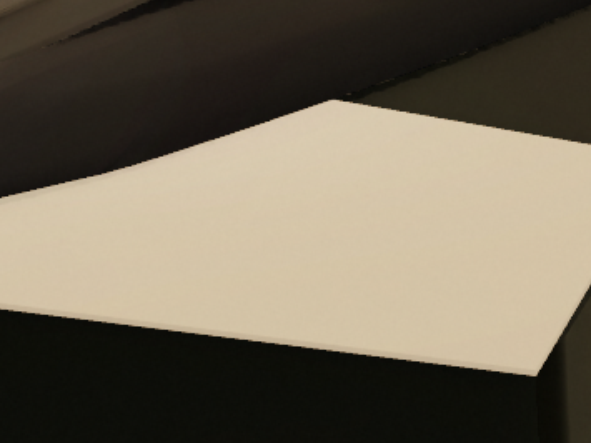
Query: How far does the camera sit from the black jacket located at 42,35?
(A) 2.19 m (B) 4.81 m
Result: A
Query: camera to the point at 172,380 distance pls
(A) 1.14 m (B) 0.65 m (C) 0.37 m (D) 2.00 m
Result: D
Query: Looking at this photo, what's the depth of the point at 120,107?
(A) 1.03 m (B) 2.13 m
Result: B
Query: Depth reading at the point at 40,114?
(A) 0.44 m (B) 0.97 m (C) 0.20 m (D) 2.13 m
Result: D
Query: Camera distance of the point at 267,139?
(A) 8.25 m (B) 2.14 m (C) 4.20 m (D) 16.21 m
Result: B
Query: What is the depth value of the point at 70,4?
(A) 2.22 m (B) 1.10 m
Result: A
